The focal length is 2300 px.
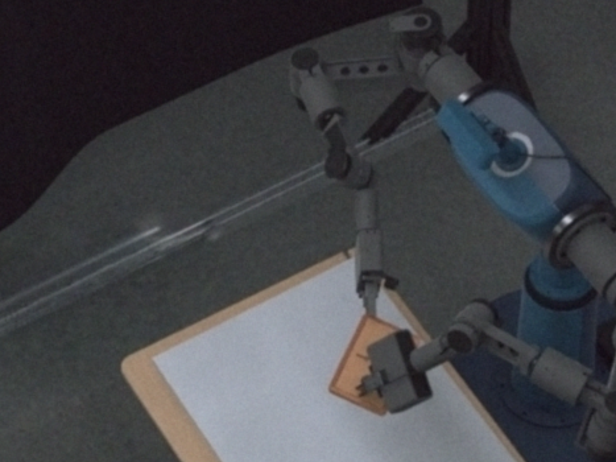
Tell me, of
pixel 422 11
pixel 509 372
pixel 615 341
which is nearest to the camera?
pixel 615 341

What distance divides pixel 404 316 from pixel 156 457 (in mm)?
804

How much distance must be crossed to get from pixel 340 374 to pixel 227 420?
419mm

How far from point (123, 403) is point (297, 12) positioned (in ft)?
3.987

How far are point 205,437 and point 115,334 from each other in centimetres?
93.8

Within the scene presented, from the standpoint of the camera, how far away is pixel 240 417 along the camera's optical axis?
4741mm

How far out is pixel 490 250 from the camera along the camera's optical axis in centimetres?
572.1

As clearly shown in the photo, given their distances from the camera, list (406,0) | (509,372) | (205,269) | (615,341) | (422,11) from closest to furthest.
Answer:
(615,341) → (422,11) → (509,372) → (205,269) → (406,0)

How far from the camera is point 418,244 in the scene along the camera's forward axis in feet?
18.829

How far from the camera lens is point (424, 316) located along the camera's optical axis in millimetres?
5606

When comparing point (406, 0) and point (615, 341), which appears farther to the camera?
point (406, 0)

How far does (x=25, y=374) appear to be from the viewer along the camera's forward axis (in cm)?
554.1

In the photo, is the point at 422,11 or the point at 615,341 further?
the point at 422,11

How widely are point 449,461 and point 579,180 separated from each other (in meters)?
0.687

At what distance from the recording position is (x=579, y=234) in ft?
14.219

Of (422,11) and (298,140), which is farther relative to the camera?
(298,140)

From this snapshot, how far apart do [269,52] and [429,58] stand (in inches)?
60.84

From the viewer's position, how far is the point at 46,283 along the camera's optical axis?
5707mm

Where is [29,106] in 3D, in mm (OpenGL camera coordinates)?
(-683, 306, -5629)

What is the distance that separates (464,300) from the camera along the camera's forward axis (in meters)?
5.630

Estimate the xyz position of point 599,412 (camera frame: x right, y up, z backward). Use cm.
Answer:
(52.1, -32.4, -412.1)

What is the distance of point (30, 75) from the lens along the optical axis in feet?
18.312

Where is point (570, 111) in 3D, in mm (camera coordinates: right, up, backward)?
(681, 310, -5987)
